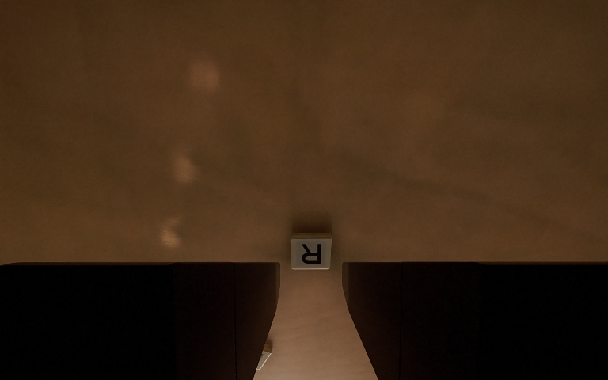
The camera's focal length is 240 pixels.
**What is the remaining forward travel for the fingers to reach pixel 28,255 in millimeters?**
13

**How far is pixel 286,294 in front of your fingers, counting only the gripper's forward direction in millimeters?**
21

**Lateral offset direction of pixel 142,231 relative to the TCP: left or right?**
left

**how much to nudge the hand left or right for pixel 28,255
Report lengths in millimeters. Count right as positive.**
-136

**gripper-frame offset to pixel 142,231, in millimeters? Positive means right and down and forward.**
(-77, -15, 8)

